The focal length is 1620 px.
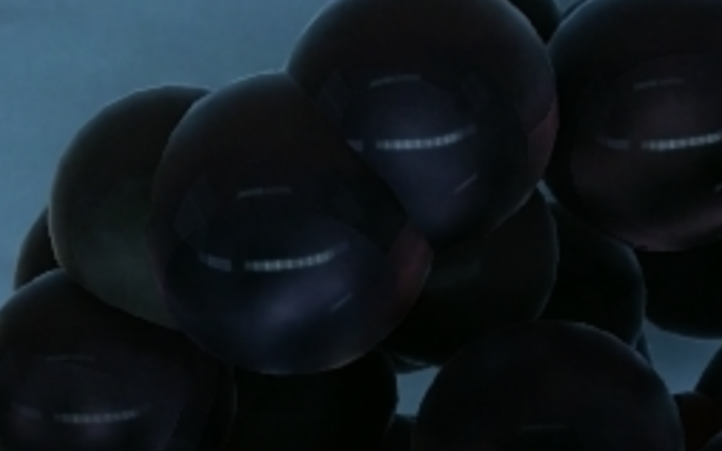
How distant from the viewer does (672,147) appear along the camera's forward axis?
11.0 cm

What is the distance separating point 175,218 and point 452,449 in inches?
1.05

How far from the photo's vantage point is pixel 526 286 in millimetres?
126

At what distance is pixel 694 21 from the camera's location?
0.112 meters

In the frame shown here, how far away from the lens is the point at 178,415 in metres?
0.110

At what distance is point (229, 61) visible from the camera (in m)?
0.168

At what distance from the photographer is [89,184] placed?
10.8 centimetres

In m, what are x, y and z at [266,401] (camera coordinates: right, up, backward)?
(-0.008, -0.014, -0.130)

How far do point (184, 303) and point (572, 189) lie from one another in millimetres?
30

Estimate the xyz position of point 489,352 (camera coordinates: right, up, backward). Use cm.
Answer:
(0.9, -0.9, -11.7)

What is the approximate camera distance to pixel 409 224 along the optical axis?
0.104m

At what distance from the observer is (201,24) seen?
16.6 cm

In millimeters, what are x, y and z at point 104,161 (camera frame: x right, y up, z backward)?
(-17, 4, -108)

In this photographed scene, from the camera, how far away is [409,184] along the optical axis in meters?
0.103
